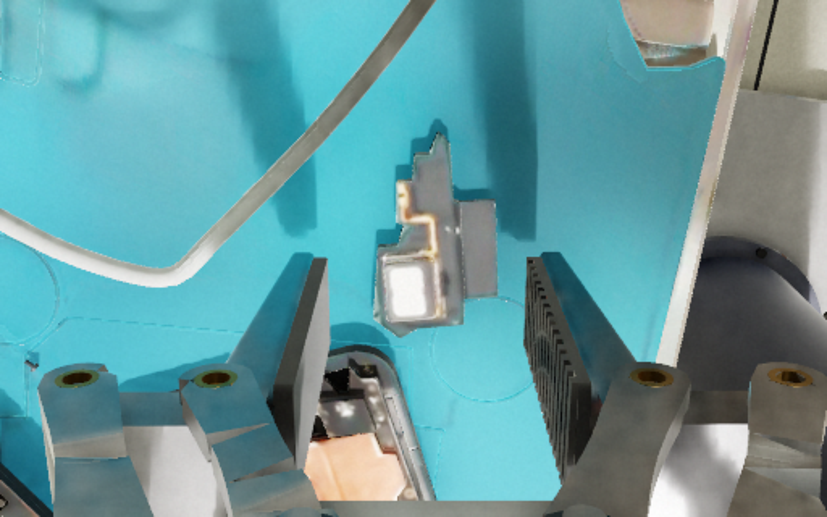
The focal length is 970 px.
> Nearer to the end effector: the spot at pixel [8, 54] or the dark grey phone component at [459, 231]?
Closer one's the dark grey phone component at [459, 231].
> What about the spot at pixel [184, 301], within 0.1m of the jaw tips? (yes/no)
Yes.
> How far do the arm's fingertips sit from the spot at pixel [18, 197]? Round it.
roughly 0.10m
